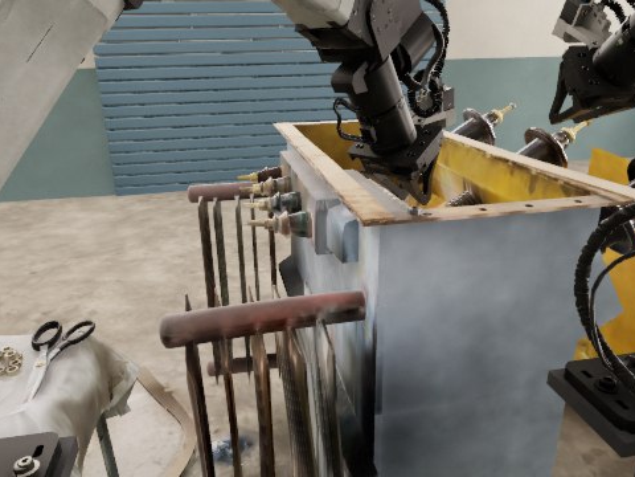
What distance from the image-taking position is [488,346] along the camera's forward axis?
793 millimetres

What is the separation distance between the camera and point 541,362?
0.825m

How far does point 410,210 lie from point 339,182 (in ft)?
0.616

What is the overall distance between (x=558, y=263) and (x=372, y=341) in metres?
0.304

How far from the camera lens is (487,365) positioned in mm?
805

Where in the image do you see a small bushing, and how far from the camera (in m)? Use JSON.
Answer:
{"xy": [294, 228], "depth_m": 0.915}

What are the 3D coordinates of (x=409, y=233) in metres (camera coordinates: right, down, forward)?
(0.127, -0.006, 0.700)

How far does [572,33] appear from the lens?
61.2 cm

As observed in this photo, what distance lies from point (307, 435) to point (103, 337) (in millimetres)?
1803

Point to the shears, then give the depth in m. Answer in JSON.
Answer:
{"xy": [40, 370], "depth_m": 0.768}

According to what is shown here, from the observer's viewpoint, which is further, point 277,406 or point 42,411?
point 277,406

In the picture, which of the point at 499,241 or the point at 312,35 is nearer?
the point at 312,35

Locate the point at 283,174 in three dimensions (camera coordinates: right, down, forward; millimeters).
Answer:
(-84, -159, 1259)

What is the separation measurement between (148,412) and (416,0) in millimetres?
1666

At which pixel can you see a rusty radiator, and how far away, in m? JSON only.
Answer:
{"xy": [179, 325], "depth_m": 0.723}

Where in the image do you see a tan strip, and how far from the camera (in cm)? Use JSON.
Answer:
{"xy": [180, 416], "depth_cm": 174.7}

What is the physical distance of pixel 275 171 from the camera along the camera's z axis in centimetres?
126.0

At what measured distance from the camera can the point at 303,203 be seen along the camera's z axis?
100.4cm

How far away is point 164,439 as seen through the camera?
1663 mm

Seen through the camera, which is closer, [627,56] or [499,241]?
[627,56]

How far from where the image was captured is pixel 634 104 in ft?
1.940
